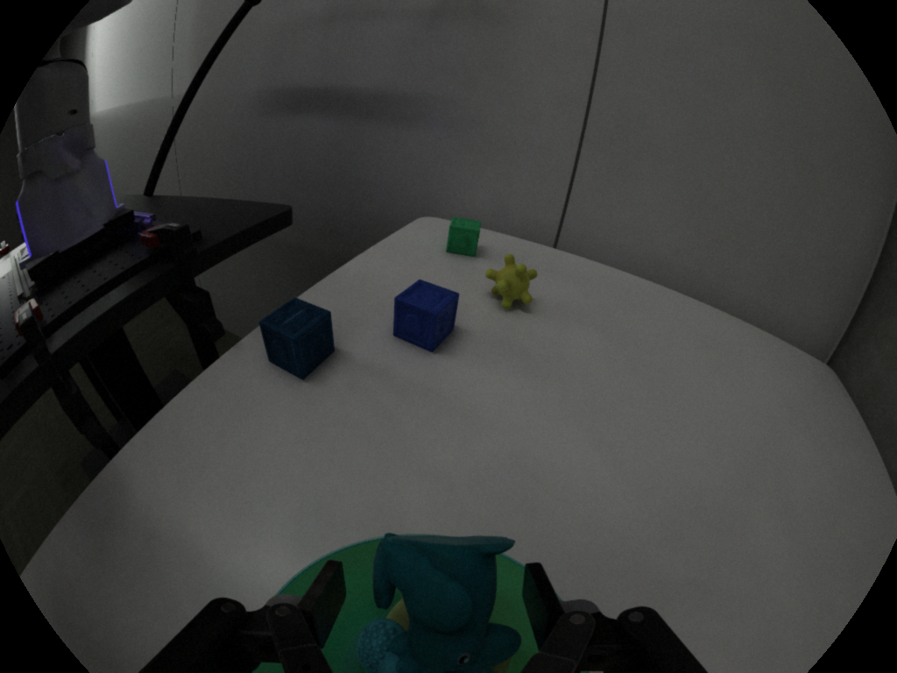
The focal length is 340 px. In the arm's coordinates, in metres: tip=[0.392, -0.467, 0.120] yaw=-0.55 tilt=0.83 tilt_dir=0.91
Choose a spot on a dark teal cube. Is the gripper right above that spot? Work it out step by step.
Dark teal cube: pixel (302, 322)
Going straight down, the gripper lands at: (430, 581)
Offset right in the image ~ -0.133 m
Offset up in the image ~ 0.219 m
Image right, in the arm's axes = (cos(yaw), sin(yaw)) = (cos(-0.55), sin(-0.55)) = (0.853, -0.523)
Image up, in the arm's axes = (-sin(yaw), cos(yaw)) = (0.523, 0.853)
Move = offset right * image right + offset up * image up = -0.133 * (0.853, -0.523) + 0.219 * (0.523, 0.853) = (0.001, 0.256) m
Target = tip + move = (0.392, -0.467) + (0.001, 0.256) = (0.393, -0.211) m
Length of the move = sqrt(0.001**2 + 0.256**2) = 0.256 m
Lined up (within 0.02 m)? 0.256 >= 0.02, so no
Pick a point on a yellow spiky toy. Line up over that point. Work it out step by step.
Yellow spiky toy: pixel (512, 287)
Going straight down, the gripper lands at: (430, 581)
Offset right in the image ~ 0.099 m
Offset up in the image ~ 0.362 m
Image right, in the arm's axes = (cos(yaw), sin(yaw)) = (cos(-0.55), sin(-0.55)) = (0.853, -0.523)
Image up, in the arm's axes = (-sin(yaw), cos(yaw)) = (0.523, 0.853)
Move = offset right * image right + offset up * image up = 0.099 * (0.853, -0.523) + 0.362 * (0.523, 0.853) = (0.274, 0.257) m
Target = tip + move = (0.392, -0.467) + (0.274, 0.257) = (0.666, -0.210) m
Length of the move = sqrt(0.274**2 + 0.257**2) = 0.376 m
Lined up before the move (within 0.02 m)? 0.376 >= 0.02, so no
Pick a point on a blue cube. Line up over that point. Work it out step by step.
Blue cube: pixel (431, 317)
Going straight down, the gripper lands at: (430, 581)
Offset right in the image ~ -0.007 m
Offset up in the image ~ 0.258 m
Image right, in the arm's axes = (cos(yaw), sin(yaw)) = (cos(-0.55), sin(-0.55)) = (0.853, -0.523)
Image up, in the arm's axes = (-sin(yaw), cos(yaw)) = (0.523, 0.853)
Move = offset right * image right + offset up * image up = -0.007 * (0.853, -0.523) + 0.258 * (0.523, 0.853) = (0.129, 0.224) m
Target = tip + move = (0.392, -0.467) + (0.129, 0.224) = (0.521, -0.243) m
Length of the move = sqrt(0.129**2 + 0.224**2) = 0.258 m
Lined up before the move (within 0.02 m)? 0.258 >= 0.02, so no
